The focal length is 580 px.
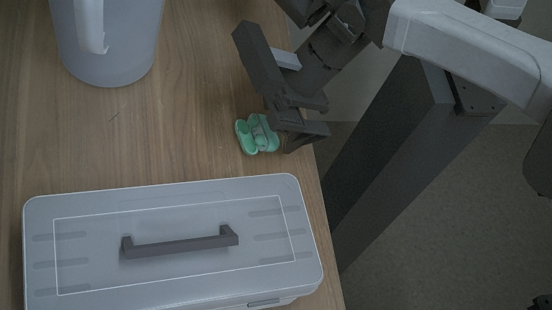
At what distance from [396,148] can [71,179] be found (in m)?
0.597

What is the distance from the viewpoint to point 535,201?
6.676 ft

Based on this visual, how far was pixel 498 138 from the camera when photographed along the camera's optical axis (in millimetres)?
2146

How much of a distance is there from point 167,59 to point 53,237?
36.2cm

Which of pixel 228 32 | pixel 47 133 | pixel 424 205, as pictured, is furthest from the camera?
pixel 424 205

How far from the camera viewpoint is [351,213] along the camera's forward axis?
51.80 inches

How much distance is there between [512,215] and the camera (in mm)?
1979

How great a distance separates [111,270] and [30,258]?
79 millimetres

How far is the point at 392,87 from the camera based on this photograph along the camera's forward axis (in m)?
1.096

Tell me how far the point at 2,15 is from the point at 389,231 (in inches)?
51.99

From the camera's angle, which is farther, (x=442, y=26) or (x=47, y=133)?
(x=47, y=133)

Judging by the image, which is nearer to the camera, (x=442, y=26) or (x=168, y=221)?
(x=442, y=26)

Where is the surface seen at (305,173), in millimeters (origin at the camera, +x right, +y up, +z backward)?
(42, -26, -825)

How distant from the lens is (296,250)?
2.133 feet

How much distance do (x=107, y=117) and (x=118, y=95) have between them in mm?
41

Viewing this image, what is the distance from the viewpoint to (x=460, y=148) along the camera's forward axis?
1.117 metres

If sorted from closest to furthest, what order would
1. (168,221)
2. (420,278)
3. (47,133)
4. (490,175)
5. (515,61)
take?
1. (515,61)
2. (168,221)
3. (47,133)
4. (420,278)
5. (490,175)

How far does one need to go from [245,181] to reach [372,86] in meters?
1.255

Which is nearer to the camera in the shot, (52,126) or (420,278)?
(52,126)

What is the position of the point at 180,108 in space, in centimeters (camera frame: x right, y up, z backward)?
(-13.5, 6.6, -83.0)

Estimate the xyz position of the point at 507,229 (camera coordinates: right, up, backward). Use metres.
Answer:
(0.769, -0.250, -1.943)

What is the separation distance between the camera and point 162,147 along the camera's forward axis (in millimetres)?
791

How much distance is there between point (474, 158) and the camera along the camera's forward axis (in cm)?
206.8
